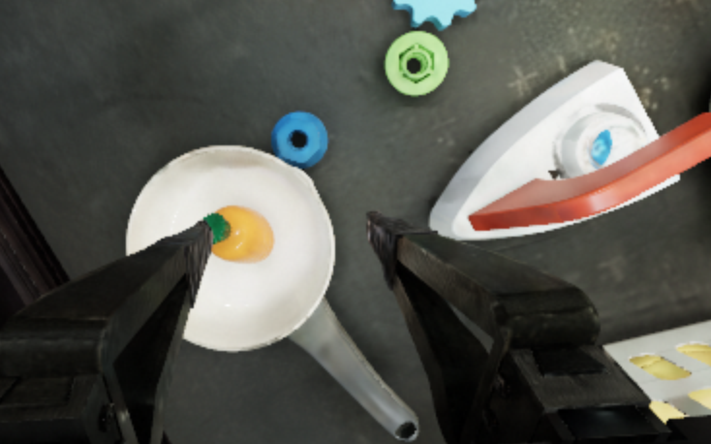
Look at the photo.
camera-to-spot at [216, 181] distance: 23 centimeters
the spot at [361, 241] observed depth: 25 centimeters
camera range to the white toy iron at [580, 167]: 21 centimeters
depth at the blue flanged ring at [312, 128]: 21 centimeters
